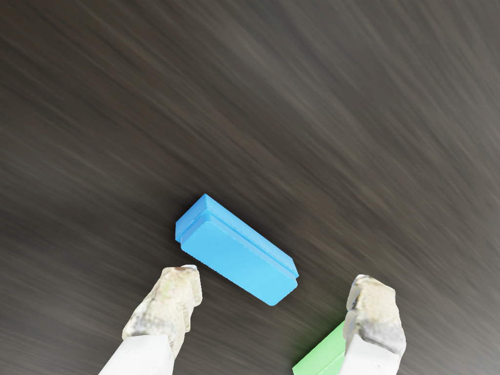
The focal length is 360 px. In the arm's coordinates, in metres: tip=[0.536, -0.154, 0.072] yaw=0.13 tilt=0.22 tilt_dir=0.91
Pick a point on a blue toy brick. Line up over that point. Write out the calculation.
Blue toy brick: pixel (205, 222)
Where the gripper would land: (240, 244)
Offset right in the picture ≈ -0.014 m
Offset up in the picture ≈ 0.011 m
Picture right, in the arm's axes = (cos(yaw), sin(yaw)) = (cos(0.13), sin(0.13)) = (0.992, 0.130)
Picture up, in the arm's axes = (-sin(yaw), cos(yaw)) = (-0.130, 0.992)
Move = offset right * picture right + offset up * picture up = -0.014 * (0.992, 0.130) + 0.011 * (-0.130, 0.992) = (-0.015, 0.009) m
Goal = tip + move = (0.536, -0.154) + (-0.015, 0.009) = (0.521, -0.145) m
Length of the move = sqrt((-0.015)^2 + 0.009^2) = 0.017 m
Lined up to begin with (within 0.02 m)? 0.017 < 0.02, so yes
